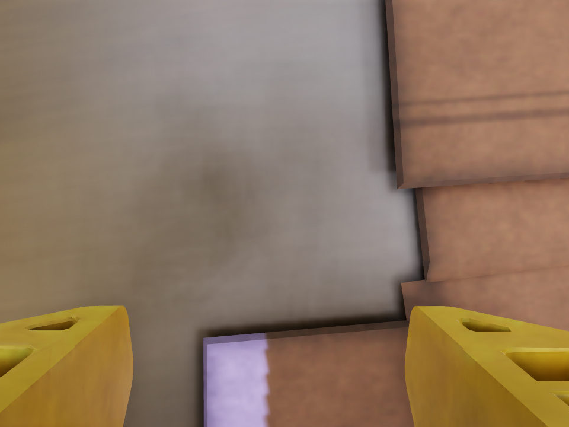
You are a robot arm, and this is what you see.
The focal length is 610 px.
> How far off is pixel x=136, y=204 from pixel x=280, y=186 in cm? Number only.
3.6
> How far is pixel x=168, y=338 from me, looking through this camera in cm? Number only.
15.0
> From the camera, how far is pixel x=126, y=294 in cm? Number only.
15.0
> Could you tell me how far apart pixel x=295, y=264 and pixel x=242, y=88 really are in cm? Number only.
4.5
